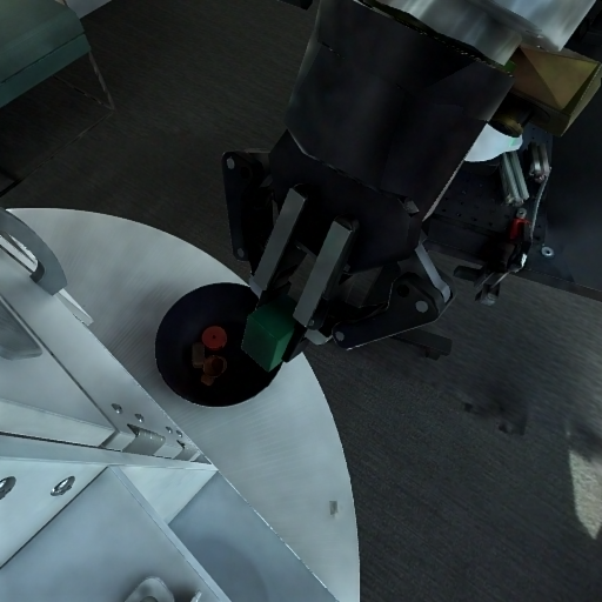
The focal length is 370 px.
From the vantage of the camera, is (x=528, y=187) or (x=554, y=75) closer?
(x=554, y=75)

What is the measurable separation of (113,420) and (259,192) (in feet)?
0.450

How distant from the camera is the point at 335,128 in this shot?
0.405ft

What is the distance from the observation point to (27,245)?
0.293 meters

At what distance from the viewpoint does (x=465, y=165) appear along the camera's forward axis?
0.631 m

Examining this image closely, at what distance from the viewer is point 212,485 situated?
402 mm

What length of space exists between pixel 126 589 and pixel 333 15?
0.669 feet

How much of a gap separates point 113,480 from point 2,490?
5.3 centimetres

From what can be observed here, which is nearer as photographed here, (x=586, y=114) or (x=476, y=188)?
(x=476, y=188)

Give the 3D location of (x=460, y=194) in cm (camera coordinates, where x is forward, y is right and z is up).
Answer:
(61.8, 26.7, 17.8)

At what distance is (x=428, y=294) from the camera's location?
0.498 feet

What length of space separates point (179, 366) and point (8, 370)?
1.366 ft

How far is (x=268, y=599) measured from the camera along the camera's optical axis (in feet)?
1.191

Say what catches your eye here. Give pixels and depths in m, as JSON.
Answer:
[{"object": "green block", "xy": [278, 329], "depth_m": 0.206}, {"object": "orange toy cup", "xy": [219, 366], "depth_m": 0.525}, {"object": "red disc", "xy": [208, 342], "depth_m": 0.531}]

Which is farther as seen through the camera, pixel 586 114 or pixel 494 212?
pixel 586 114

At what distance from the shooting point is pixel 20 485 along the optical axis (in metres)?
0.104

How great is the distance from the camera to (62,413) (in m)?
0.118

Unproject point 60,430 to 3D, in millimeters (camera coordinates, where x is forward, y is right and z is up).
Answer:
(121, -79, -42)
